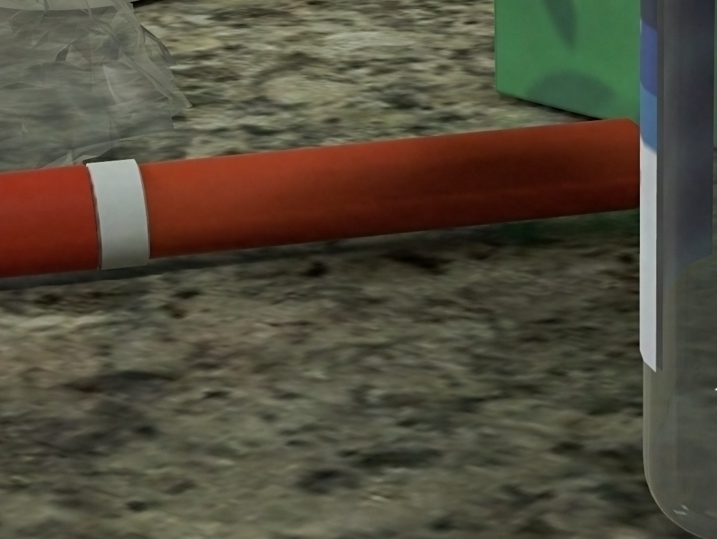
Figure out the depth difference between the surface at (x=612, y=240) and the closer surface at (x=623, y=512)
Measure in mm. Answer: about 112mm
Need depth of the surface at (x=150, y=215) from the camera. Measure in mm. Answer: about 455mm
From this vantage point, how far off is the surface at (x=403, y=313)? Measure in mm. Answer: about 441mm
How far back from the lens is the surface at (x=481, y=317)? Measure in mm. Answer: about 438mm
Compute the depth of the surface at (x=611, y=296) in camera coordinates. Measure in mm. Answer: about 446mm
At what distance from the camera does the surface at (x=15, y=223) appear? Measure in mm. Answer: about 449mm
